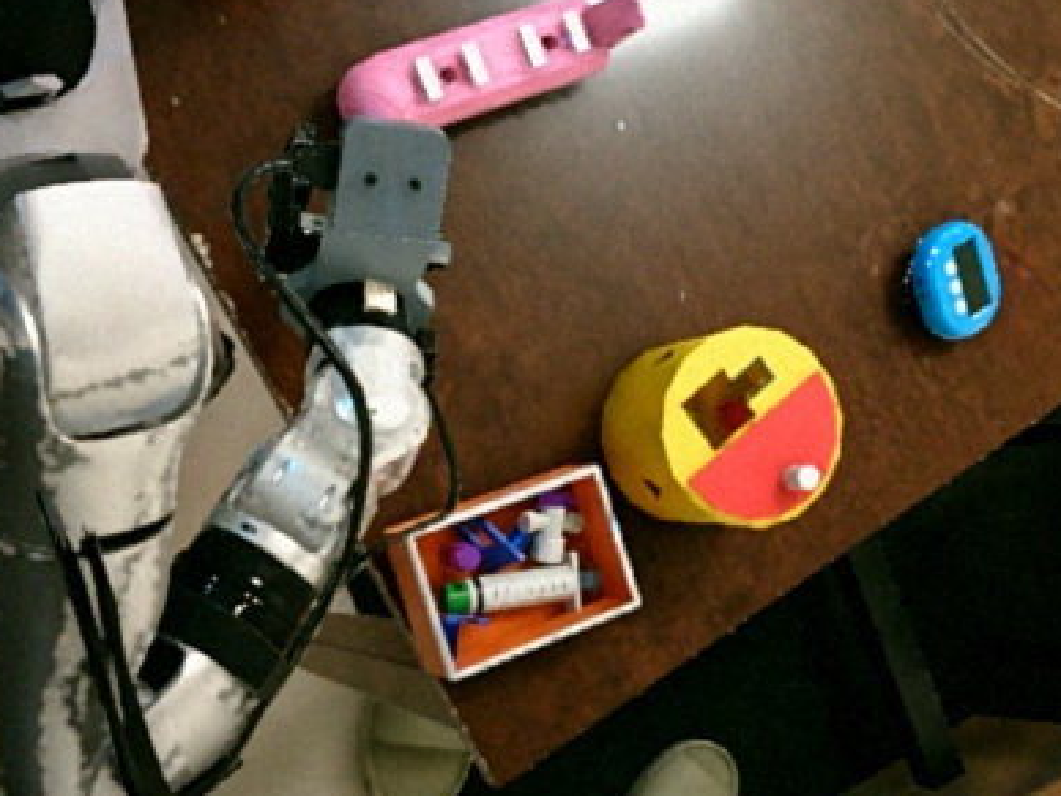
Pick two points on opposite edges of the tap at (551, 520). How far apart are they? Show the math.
Physical span ≈ 4.4 cm
Edges: (530, 555), (569, 492)
Apparent span = sqrt((569 - 530)^2 + (555 - 492)^2) = 74 px
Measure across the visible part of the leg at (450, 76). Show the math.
Physical span ≈ 18.8 cm
Edges: (339, 111), (647, 16)
Apparent span = sqrt((647 - 339)^2 + (111 - 16)^2) = 322 px
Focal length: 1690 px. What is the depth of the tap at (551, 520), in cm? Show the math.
Distance = focal length * physical span / apparent span = 1690 * 4.4 / 74 = 100.5 cm
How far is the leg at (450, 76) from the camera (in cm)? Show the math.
Distance = focal length * physical span / apparent span = 1690 * 18.8 / 322 = 98.7 cm
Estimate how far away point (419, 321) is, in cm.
84.1
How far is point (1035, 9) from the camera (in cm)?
123.4
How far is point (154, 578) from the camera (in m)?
0.64
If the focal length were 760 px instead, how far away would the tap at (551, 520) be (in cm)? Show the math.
Distance = focal length * physical span / apparent span = 760 * 4.4 / 74 = 45.2 cm
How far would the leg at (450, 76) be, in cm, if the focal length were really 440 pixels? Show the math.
Distance = focal length * physical span / apparent span = 440 * 18.8 / 322 = 25.7 cm
